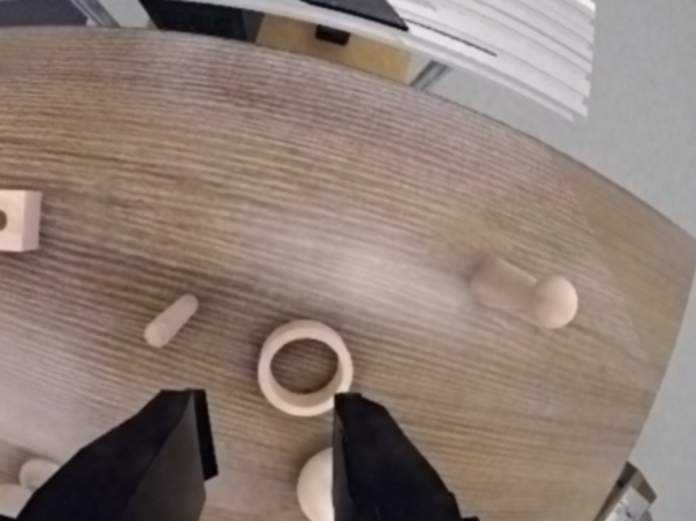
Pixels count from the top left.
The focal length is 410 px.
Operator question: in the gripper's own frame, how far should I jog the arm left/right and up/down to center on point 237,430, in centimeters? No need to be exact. Go 2 cm left and 6 cm down.
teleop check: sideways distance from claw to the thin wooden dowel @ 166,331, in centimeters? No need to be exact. I'd say 4 cm left.
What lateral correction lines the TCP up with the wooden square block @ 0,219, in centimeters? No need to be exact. Estimate: 14 cm left.
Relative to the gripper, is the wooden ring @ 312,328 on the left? No.
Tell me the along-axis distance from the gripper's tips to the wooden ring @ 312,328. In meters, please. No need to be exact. The wooden ring @ 312,328 is 0.08 m ahead.
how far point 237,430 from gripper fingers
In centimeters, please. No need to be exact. It's 11 cm.
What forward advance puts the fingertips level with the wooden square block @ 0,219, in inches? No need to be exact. Close to 4 in.
